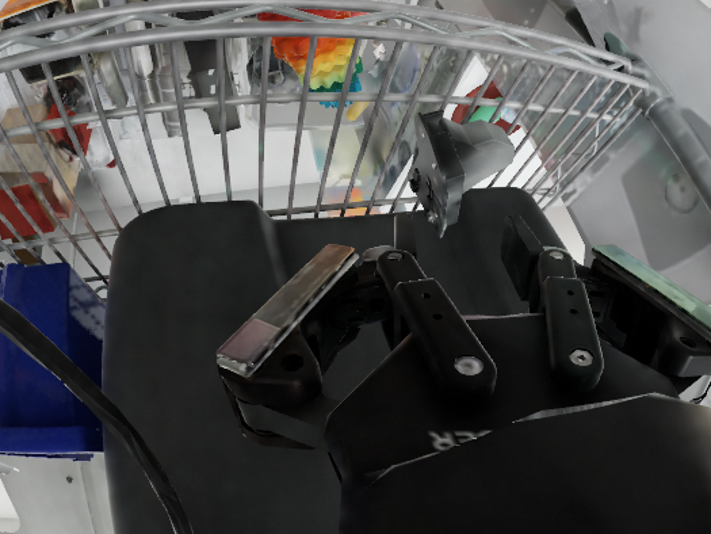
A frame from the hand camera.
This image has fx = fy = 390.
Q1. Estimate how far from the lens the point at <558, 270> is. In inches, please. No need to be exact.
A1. Roughly 4 inches

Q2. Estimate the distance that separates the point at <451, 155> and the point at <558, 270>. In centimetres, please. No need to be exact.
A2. Roughly 10 centimetres

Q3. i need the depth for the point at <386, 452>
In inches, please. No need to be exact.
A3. Roughly 3 inches

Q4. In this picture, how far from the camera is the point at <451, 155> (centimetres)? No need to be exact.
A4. Roughly 19 centimetres

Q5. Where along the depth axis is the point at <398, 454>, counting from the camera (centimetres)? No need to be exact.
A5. Roughly 7 centimetres

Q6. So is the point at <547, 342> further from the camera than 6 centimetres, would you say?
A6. Yep

